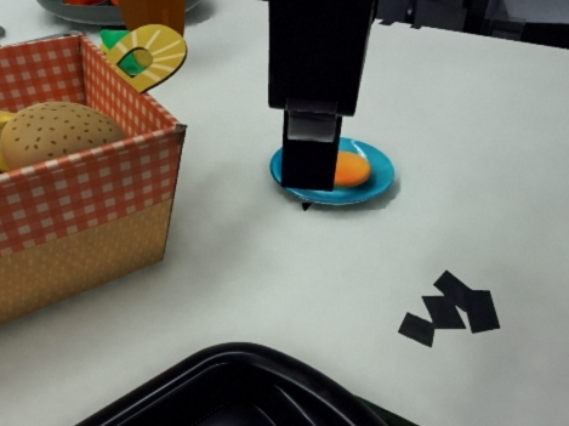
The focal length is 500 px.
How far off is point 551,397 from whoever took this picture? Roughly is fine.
25 cm
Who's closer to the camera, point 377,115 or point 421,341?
point 421,341
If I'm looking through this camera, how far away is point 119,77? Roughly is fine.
32 cm
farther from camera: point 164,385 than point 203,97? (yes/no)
no
